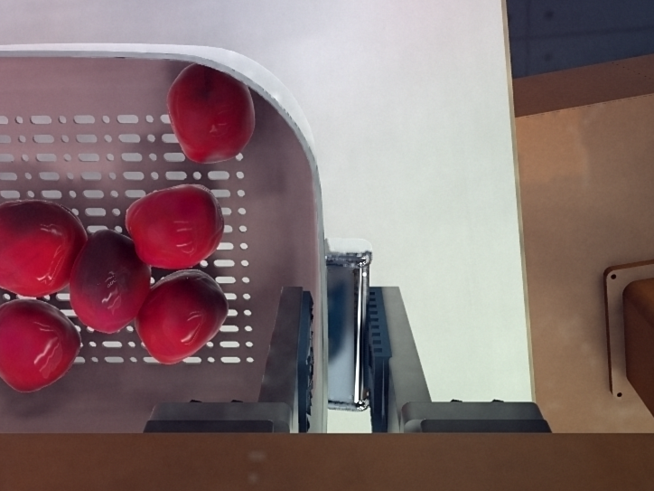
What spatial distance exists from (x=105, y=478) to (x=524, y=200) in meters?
0.79

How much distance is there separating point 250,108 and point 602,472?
14.4cm

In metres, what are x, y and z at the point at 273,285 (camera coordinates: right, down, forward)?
(-0.019, 0.014, 0.269)

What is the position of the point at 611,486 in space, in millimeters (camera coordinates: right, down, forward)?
(44, 37, 120)

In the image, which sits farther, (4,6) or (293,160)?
(4,6)

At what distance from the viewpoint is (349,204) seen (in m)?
0.33

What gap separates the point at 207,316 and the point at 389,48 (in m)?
0.13

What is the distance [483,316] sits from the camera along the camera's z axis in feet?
1.13

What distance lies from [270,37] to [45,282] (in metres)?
0.13

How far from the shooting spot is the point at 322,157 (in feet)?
1.04

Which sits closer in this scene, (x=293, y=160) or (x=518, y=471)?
(x=518, y=471)

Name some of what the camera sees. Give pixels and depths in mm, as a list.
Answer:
- red cherry (123, 290): 238 mm

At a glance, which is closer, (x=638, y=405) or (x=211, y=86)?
(x=211, y=86)

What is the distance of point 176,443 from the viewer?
0.428 ft

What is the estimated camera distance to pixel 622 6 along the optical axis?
3.426 ft

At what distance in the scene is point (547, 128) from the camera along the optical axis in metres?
0.83

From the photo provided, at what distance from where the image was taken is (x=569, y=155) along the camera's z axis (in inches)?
33.26

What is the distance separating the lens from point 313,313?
0.862ft
